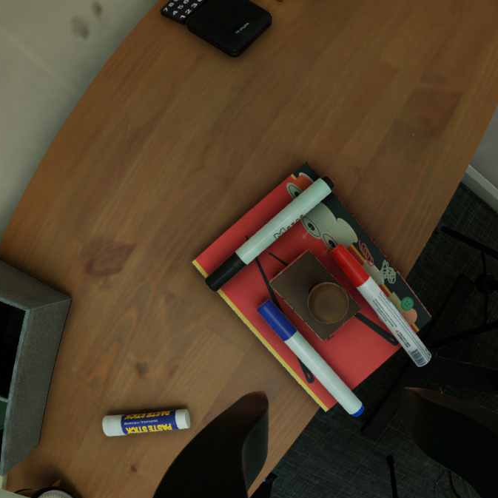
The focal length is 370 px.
Q1. I need the width of the wooden stamp at <309, 302>. Give it in mm.
A1. 40

Q2. The wooden stamp at <309, 302> — how long is it? Give it in mm.
A2. 64

Q3. What is the depth value of the black case at <212, 26>? Give it in mm.
A3. 289

